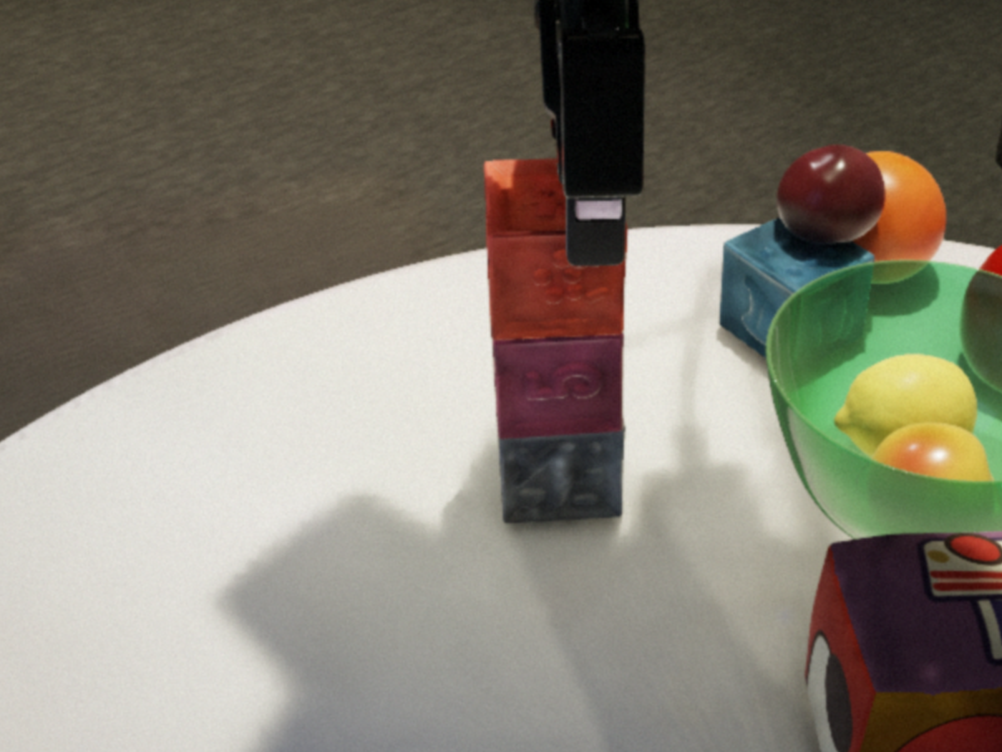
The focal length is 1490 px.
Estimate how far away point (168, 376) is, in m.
0.736
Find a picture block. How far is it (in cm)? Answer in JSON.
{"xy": [931, 659], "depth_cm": 51.7}
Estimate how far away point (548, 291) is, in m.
0.592
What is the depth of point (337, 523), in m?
0.663
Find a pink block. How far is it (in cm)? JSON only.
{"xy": [548, 379], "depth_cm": 62.1}
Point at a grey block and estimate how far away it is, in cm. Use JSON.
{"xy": [594, 463], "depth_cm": 65.5}
